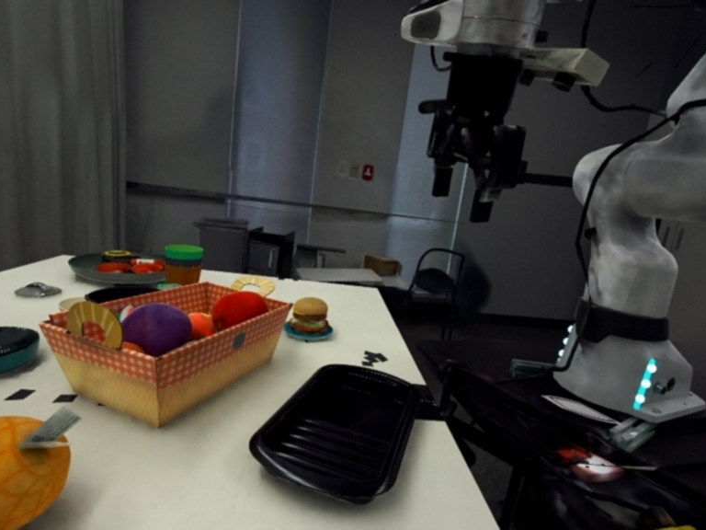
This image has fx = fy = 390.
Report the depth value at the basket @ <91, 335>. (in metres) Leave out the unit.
0.509
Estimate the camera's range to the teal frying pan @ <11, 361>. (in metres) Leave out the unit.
0.516
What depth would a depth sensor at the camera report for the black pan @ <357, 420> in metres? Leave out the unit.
0.505
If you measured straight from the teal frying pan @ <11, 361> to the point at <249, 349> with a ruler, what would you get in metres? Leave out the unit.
0.295
